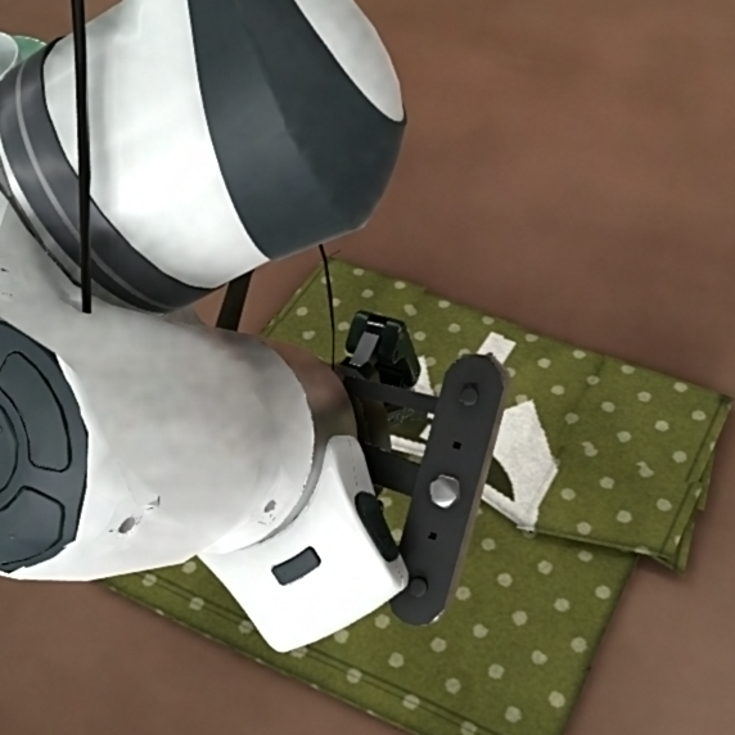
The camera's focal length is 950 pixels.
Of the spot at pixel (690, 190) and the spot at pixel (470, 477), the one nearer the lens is the spot at pixel (470, 477).
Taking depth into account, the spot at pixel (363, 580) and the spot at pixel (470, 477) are 63 mm apart.
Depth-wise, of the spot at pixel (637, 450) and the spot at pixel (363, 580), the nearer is the spot at pixel (363, 580).
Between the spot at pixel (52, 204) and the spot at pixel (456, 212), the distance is 521 mm.
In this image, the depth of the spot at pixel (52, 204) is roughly 294 mm.
